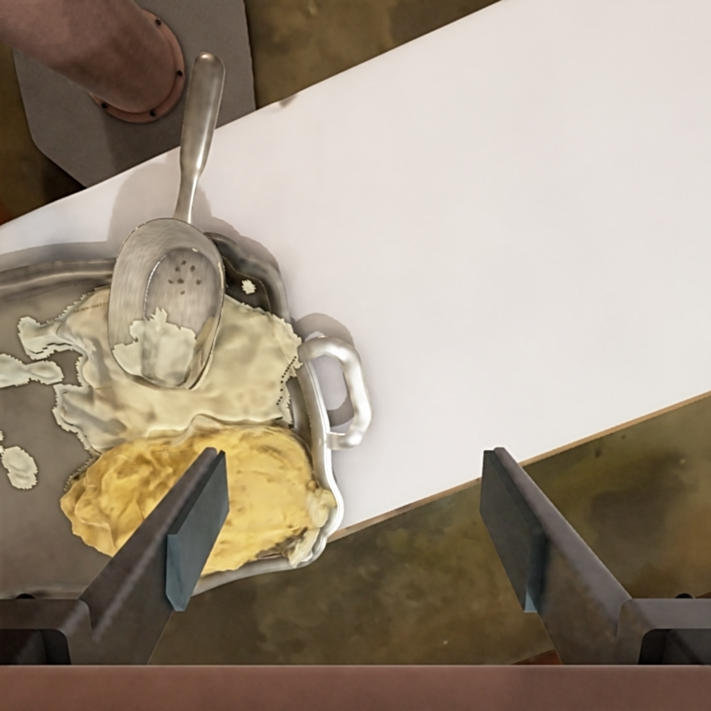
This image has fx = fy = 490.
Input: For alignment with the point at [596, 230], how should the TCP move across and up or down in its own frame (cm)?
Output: 21.9cm to the right, then 7.7cm up.
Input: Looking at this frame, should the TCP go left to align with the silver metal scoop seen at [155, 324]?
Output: Yes.
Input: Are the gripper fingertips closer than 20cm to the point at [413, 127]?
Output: No.
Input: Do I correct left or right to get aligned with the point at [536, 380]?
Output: Right.
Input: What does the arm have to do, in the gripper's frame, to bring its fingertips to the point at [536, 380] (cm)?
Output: 17.7cm to the right, then 6.5cm down, then 32.1cm forward.
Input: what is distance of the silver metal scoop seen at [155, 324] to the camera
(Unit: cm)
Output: Approx. 42.9cm.
